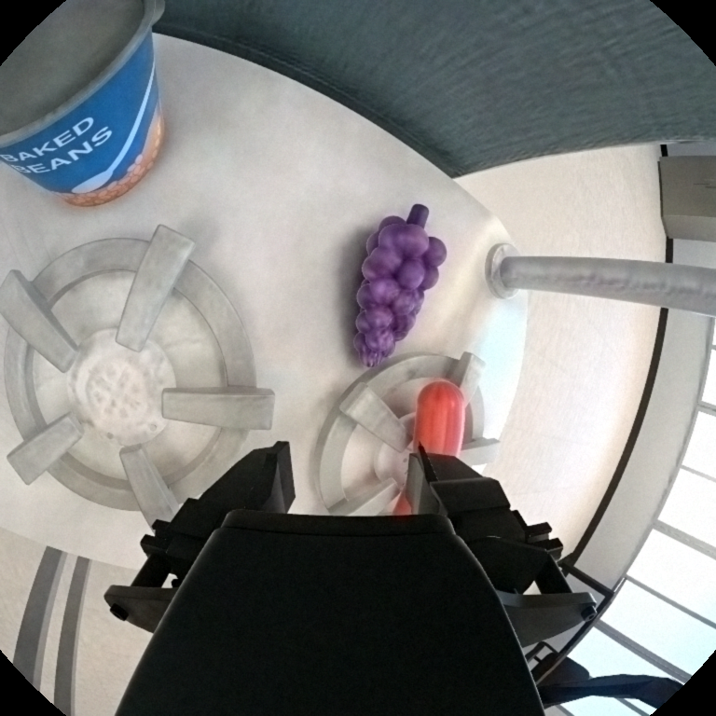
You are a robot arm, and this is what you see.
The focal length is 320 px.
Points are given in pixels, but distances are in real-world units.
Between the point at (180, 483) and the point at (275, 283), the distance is 4.2 inches.
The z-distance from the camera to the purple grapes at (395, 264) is 5.3 inches.
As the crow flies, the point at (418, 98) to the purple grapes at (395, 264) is 5.7 inches.
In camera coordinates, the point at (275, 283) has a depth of 5.6 inches.
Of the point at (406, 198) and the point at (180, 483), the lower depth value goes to the point at (180, 483).
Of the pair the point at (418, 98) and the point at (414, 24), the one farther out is the point at (418, 98).
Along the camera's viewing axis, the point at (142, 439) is 4.6 inches out.
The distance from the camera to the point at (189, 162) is 4.4 inches.
